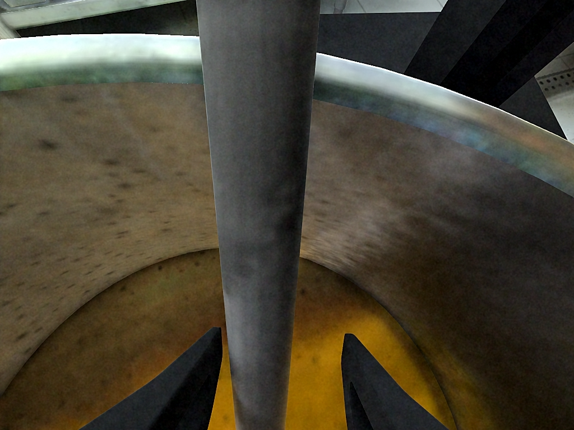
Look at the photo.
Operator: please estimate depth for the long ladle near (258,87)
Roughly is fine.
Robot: 5 cm
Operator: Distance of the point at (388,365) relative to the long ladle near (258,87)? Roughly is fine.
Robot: 25 cm
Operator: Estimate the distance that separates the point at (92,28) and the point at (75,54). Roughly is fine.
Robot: 111 cm
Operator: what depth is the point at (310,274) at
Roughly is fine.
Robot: 26 cm
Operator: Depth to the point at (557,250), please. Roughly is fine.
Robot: 9 cm
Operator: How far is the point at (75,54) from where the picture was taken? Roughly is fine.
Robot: 7 cm
